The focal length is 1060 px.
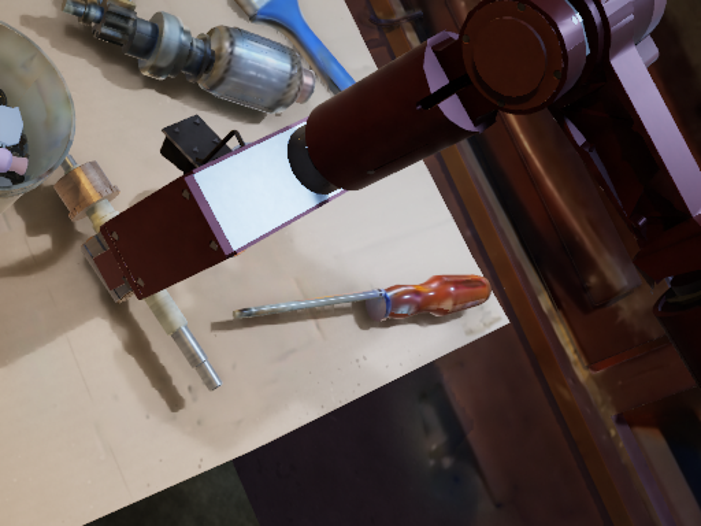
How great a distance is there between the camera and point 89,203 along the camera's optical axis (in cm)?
65.0

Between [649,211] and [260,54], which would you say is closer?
[649,211]

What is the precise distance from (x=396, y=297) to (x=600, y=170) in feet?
1.105

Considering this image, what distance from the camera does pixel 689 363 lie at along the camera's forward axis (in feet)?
1.546

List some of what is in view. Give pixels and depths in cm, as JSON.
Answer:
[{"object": "pale purple cylinder", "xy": [4, 156], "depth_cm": 60.9}, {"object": "long armature", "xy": [266, 71], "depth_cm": 76.7}, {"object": "red handled screwdriver", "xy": [423, 295], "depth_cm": 80.5}]

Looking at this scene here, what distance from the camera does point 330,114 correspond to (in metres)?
0.495

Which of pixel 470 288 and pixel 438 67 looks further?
pixel 470 288

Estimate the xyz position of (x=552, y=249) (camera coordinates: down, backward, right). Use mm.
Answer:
(-12, -1000, 191)

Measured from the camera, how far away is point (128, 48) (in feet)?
2.399

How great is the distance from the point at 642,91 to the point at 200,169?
201 millimetres

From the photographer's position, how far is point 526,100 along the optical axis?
43.7 cm

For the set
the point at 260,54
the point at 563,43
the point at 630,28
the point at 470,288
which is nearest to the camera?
the point at 563,43

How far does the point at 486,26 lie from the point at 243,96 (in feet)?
1.212

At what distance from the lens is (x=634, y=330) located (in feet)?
3.139

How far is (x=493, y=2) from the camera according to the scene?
1.401 ft

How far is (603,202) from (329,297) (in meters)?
0.323

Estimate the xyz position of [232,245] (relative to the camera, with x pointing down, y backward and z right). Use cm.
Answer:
(-0.8, -48.9, -5.5)

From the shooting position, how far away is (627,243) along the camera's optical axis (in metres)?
0.942
